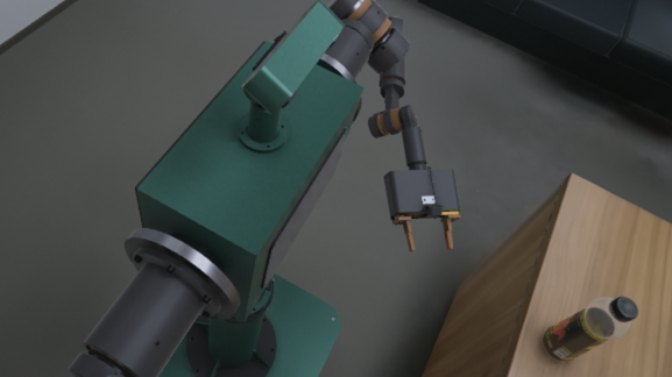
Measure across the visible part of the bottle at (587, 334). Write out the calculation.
Physical span ≈ 6.9 cm
Edges: (576, 313), (594, 347)
Apparent span = √((594 − 576)² + (347 − 313)²) = 38 px
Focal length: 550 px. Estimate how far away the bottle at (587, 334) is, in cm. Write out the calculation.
Distance from the camera = focal length × physical span / apparent span = 550 × 6.9 / 38 = 99.9 cm
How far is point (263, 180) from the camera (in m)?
0.689
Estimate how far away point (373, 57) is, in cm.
102.0
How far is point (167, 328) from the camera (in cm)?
62.6
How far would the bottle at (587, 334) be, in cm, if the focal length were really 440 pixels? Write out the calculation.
Distance from the camera = focal length × physical span / apparent span = 440 × 6.9 / 38 = 79.9 cm
